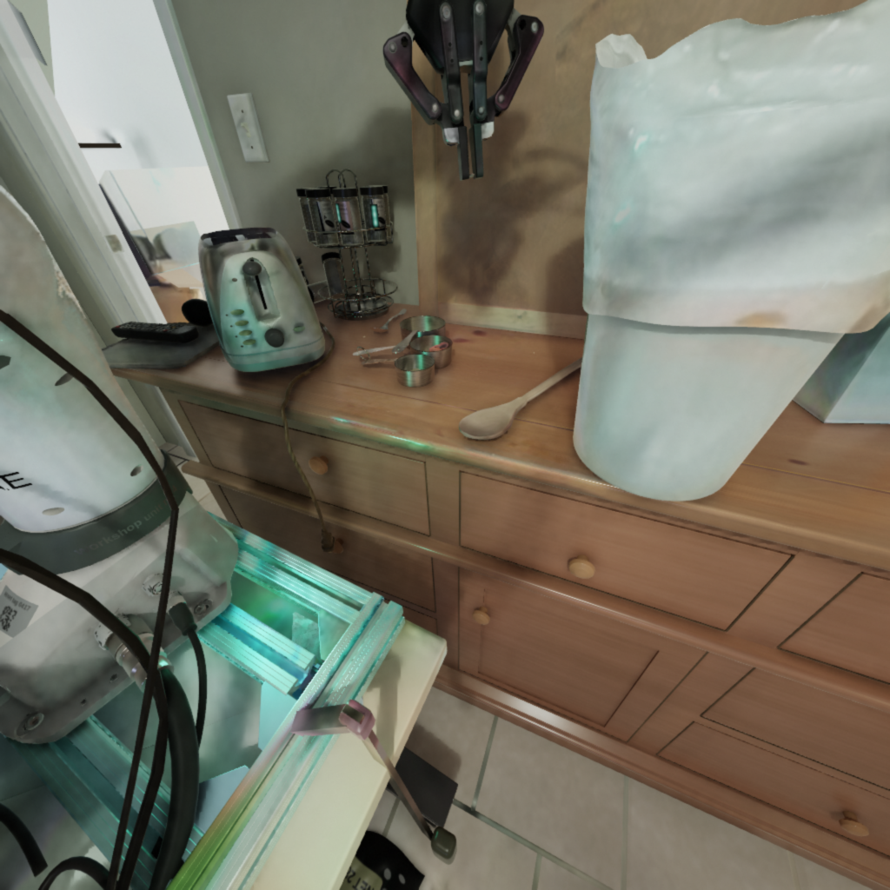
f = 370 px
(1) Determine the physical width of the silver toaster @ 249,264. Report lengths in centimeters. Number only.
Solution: 14.4
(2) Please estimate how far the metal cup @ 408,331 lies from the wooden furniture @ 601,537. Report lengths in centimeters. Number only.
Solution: 45.3
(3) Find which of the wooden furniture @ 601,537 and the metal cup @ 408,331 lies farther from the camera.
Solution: metal cup
